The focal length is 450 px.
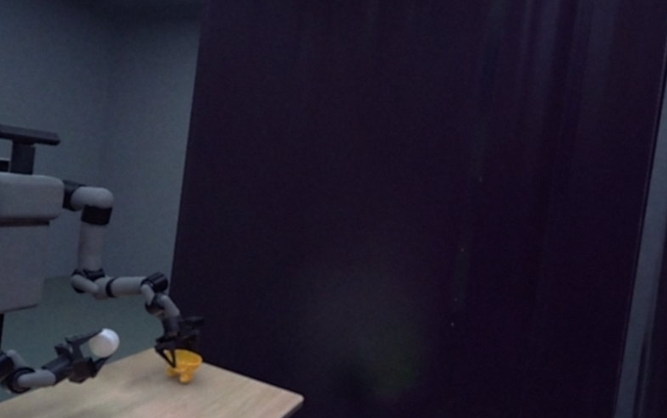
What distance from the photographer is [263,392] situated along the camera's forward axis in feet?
4.498

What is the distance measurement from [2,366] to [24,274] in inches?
18.78

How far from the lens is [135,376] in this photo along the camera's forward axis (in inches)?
54.35

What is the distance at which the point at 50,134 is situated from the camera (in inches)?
56.37

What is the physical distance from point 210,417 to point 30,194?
0.830 metres

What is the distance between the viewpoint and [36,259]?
4.717ft

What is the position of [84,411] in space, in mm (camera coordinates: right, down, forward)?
(-625, 504, 1168)

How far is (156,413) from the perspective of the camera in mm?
1196

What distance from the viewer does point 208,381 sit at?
4.614 feet

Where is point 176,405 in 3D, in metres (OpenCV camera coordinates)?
(-0.424, 0.526, 1.244)

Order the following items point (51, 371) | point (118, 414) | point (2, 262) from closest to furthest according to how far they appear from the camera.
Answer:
point (51, 371) < point (118, 414) < point (2, 262)

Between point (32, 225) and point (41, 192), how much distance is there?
10.9cm

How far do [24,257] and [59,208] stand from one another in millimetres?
171

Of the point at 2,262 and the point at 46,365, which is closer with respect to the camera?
the point at 46,365

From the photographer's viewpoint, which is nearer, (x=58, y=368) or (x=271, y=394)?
(x=58, y=368)

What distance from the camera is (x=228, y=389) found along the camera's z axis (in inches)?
53.81

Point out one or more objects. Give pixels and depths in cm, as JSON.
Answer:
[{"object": "yellow soap dish", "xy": [183, 365], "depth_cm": 134.6}]

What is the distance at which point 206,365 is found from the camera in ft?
4.958
